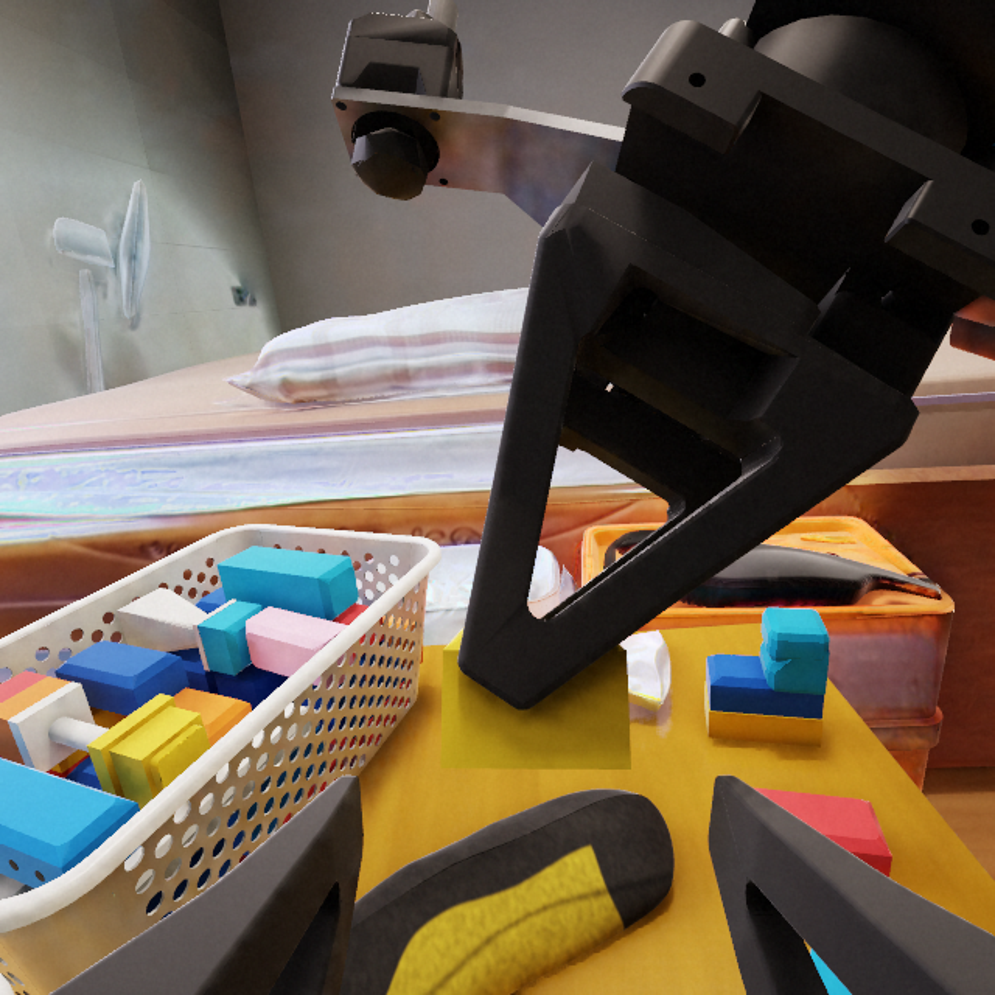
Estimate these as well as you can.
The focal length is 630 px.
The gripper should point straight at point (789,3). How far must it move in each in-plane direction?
Right by 5.3 centimetres / up by 13.7 centimetres.
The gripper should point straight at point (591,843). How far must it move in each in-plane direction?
Right by 3.8 centimetres / down by 16.4 centimetres.
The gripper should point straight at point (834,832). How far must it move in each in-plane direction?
Right by 15.3 centimetres / down by 15.9 centimetres.
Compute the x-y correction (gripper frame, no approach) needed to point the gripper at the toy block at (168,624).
Left by 21.6 centimetres / down by 11.4 centimetres.
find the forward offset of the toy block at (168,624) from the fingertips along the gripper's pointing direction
27.8 centimetres.
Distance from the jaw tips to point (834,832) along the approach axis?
15.6 centimetres.
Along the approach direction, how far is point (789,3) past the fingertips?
6.8 centimetres.
